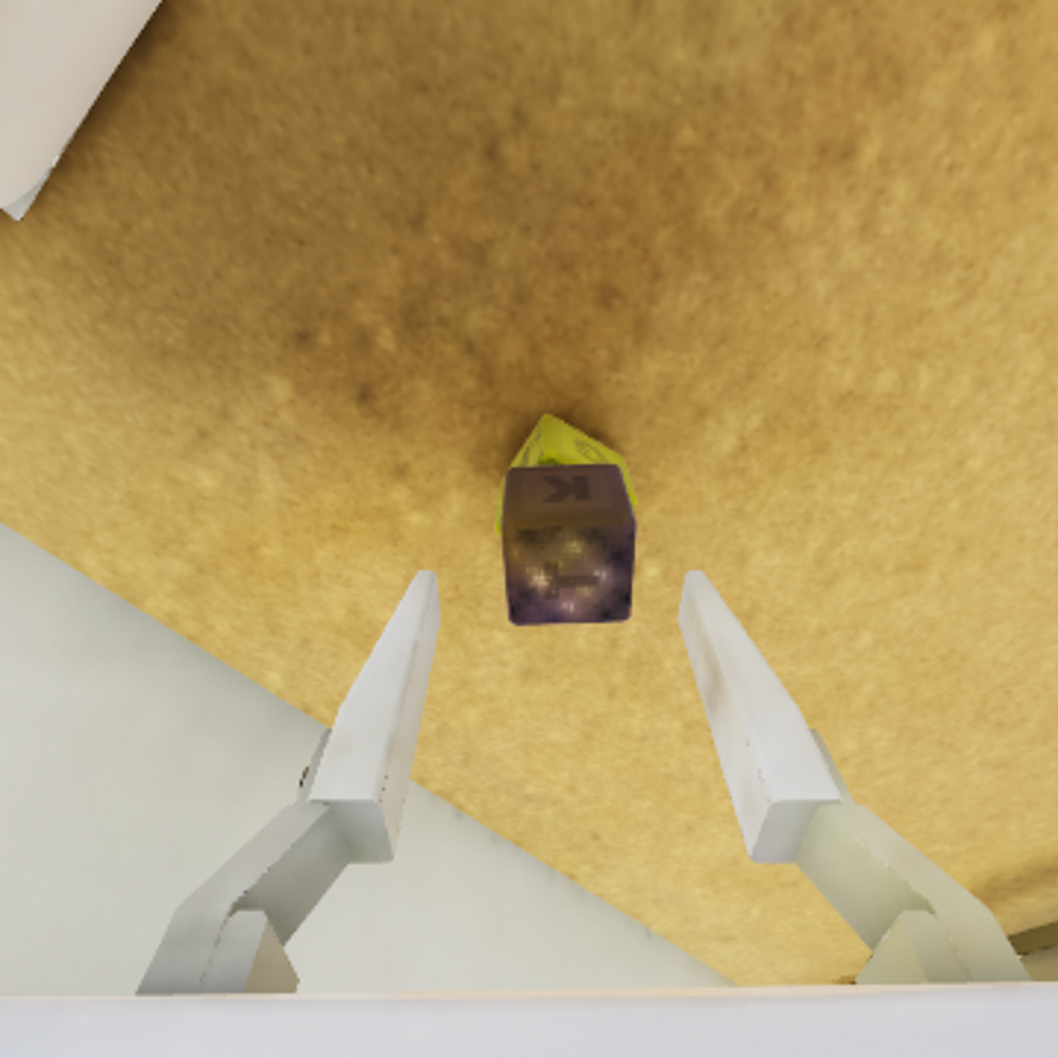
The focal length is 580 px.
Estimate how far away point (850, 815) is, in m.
0.10
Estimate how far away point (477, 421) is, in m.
0.21
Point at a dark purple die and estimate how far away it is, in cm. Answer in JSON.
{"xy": [553, 571], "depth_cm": 16.0}
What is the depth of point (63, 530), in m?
0.24
